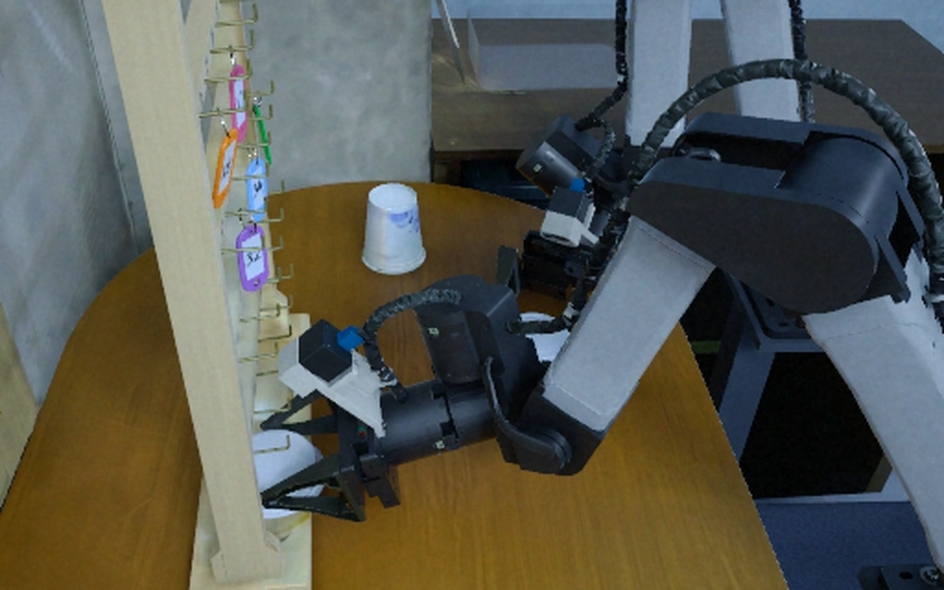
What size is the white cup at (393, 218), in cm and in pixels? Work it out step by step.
Actual span: about 9.6 cm
Opposite edges: (393, 184), (393, 274)
Span in pixels = 274 - 184 = 90 px
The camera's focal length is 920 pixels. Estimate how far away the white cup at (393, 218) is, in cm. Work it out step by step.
Depth = focal length * actual span / span in pixels = 920 * 9.6 / 90 = 98.1 cm
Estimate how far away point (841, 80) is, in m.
0.456
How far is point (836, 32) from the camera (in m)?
1.430
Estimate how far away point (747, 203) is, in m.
0.450
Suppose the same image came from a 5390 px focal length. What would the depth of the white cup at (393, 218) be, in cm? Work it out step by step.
Depth = focal length * actual span / span in pixels = 5390 * 9.6 / 90 = 574.9 cm
